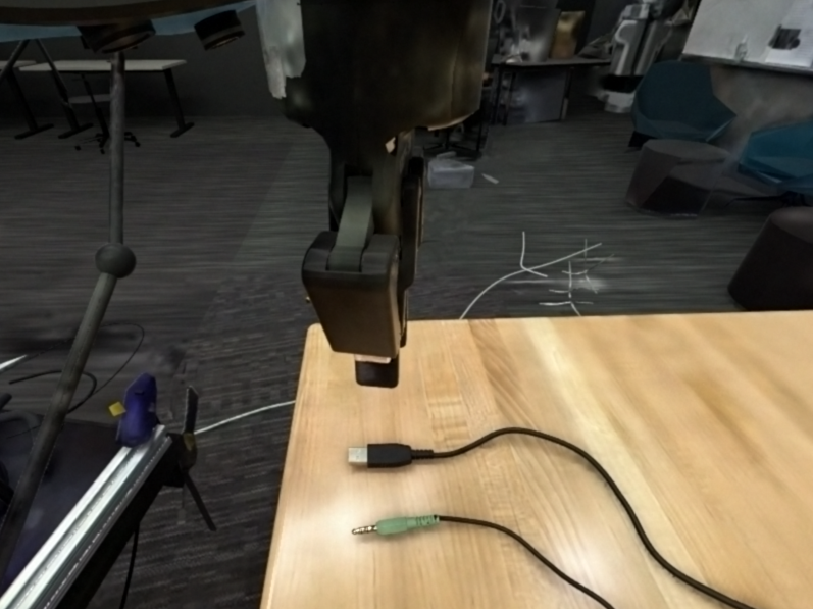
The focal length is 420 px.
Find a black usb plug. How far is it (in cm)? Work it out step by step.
Location: (398, 459)
Endpoints: (348, 455), (433, 455)
Apparent span = 433 - 348 = 85 px
True span: about 5.7 cm
Distance from the camera = focal length * true span / apparent span = 420 * 5.7 / 85 = 28.2 cm
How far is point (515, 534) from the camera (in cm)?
24.0
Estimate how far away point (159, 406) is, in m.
1.587
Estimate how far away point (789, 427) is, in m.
0.302
